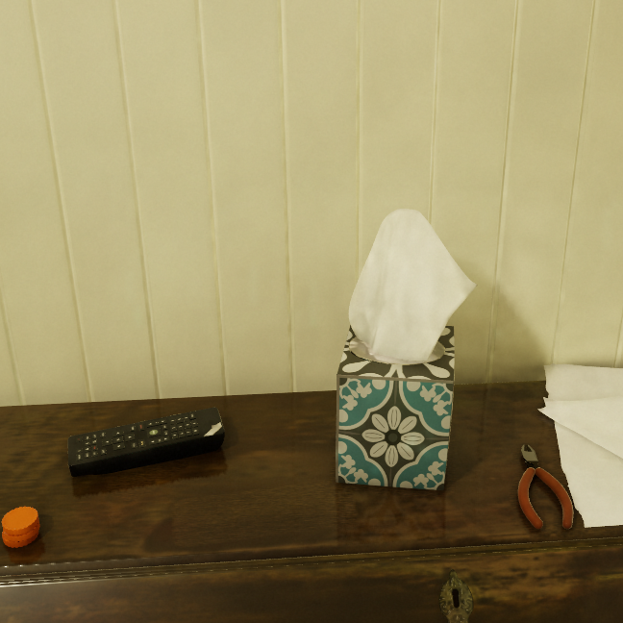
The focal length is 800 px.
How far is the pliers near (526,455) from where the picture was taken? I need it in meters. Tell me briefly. 0.852 m.
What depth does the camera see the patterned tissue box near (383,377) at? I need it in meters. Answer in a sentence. That's 0.766 m.
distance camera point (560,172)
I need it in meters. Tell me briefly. Estimated at 0.903 m.
